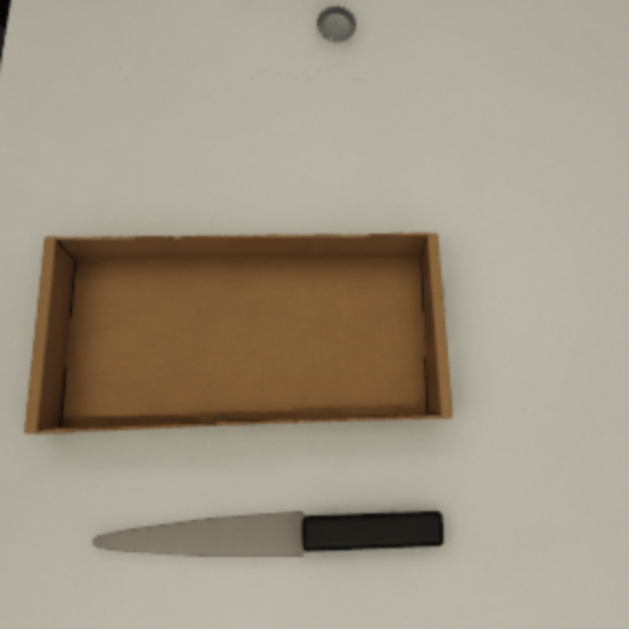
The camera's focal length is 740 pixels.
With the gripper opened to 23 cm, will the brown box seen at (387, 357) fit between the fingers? Yes.
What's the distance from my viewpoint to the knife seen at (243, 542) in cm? Around 46.5 cm.
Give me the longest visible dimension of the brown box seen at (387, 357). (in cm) Around 25.1 cm.
